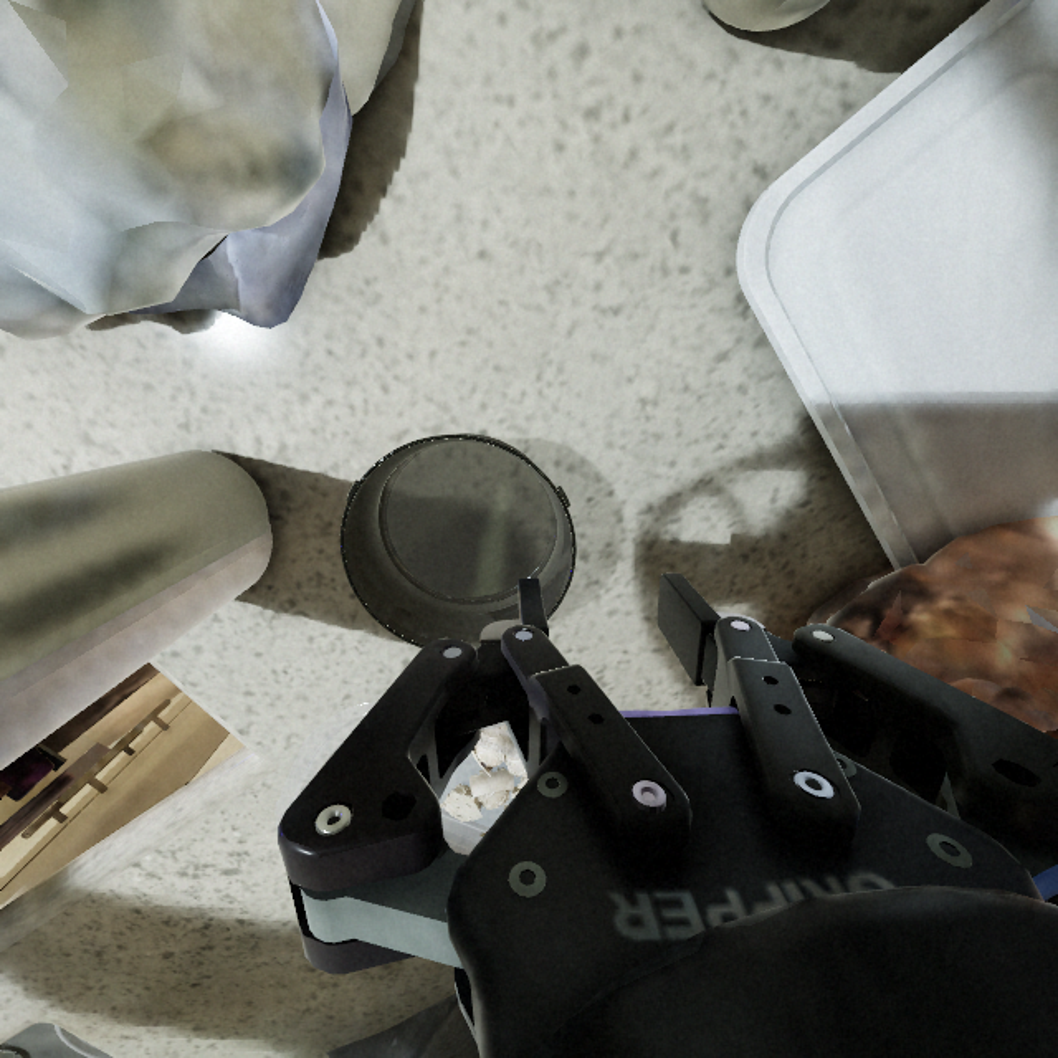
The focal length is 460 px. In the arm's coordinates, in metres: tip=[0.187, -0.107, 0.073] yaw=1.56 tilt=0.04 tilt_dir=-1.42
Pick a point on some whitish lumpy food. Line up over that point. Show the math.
Whitish lumpy food: at (485, 787)
Going straight down, the gripper lands at: (570, 522)
Offset right in the picture ≈ -0.054 m
Offset up in the picture ≈ -0.175 m
Picture right, in the arm's axes = (cos(yaw), sin(yaw)) = (cos(1.56), sin(1.56)) = (0.011, 1.000)
Picture up, in the arm's axes = (-sin(yaw), cos(yaw)) = (-1.000, 0.011)
Move = offset right × picture right + offset up × picture up = -0.054 × (0.011, 1.000) + (-0.175) × (-1.000, 0.011) = (0.174, -0.056) m
Target = tip + move = (0.187, -0.107) + (0.174, -0.056) = (0.361, -0.163) m
Length of the move = √(0.174² + (-0.056)²) = 0.183 m
Lined up already (within 0.02 m)? 0.183 ≥ 0.02, so no
